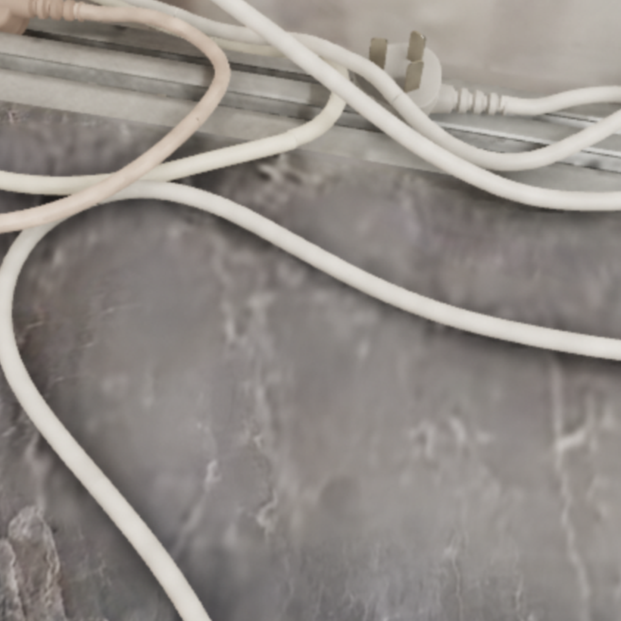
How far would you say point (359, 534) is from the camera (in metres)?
0.289

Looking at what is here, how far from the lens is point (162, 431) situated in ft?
0.998

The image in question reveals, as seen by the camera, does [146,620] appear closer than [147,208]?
Yes

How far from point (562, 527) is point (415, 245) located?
0.104m

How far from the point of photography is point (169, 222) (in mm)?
340

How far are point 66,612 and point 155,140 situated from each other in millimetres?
166

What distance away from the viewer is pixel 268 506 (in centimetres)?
29.3

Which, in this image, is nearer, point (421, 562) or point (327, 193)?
point (421, 562)

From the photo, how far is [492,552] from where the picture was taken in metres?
0.287

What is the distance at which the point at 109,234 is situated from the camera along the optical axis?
13.31 inches

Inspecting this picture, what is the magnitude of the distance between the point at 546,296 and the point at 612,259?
2.8 cm

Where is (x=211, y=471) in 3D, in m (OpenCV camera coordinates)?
(-0.030, 0.048, 0.298)

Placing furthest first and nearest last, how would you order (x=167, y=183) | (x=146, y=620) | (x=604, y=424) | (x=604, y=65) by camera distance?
(x=604, y=65) > (x=167, y=183) > (x=604, y=424) > (x=146, y=620)

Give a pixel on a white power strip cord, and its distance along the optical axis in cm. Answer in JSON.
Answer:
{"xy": [442, 158], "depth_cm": 33.2}

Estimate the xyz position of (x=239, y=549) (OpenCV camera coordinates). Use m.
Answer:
(-0.021, 0.069, 0.287)

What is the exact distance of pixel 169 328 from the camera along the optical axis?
32.1 centimetres

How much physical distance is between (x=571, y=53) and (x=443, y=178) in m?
0.107

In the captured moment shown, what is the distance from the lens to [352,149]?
14.88 inches
